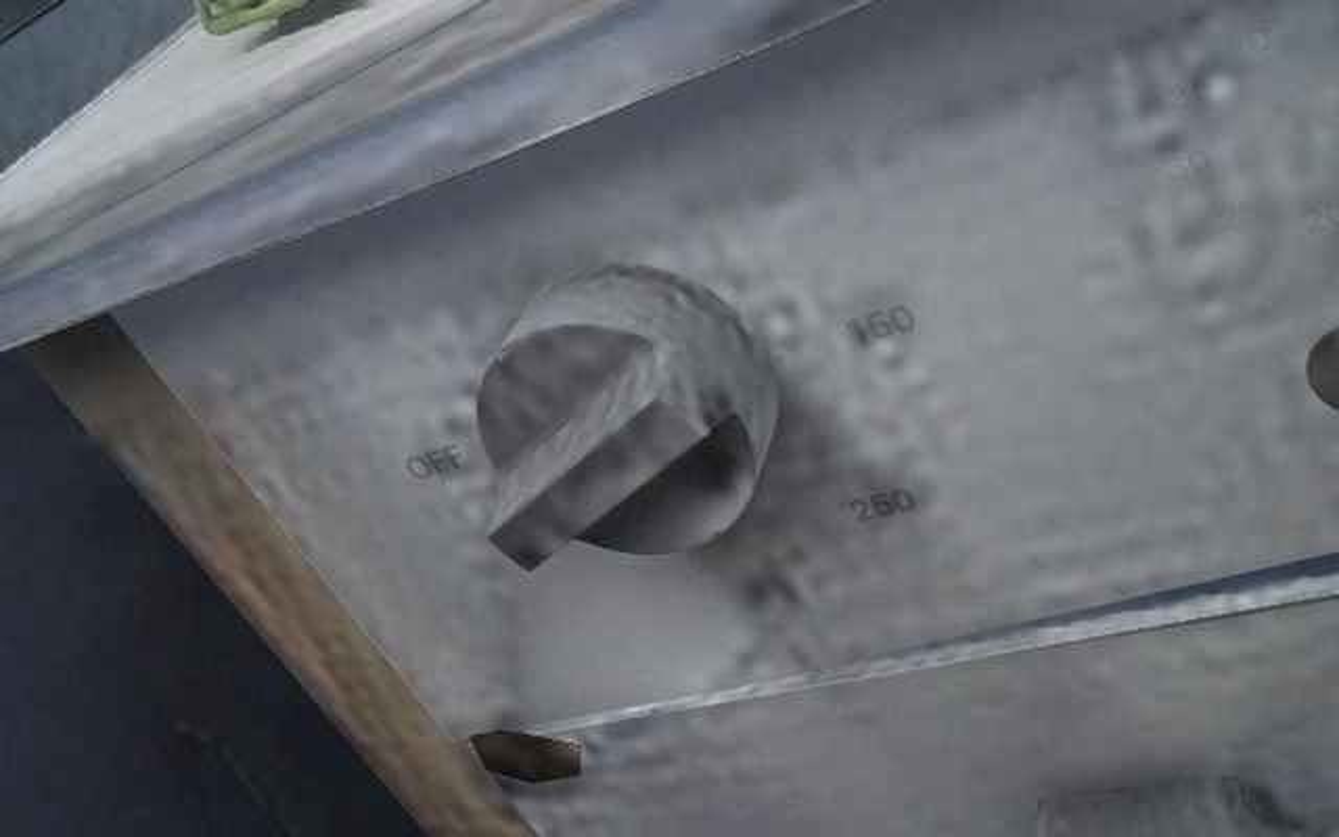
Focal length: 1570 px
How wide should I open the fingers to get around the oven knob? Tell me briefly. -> The width of the oven knob is 41 mm.
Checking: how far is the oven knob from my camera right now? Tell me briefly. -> From the lens, the oven knob is about 201 mm away.
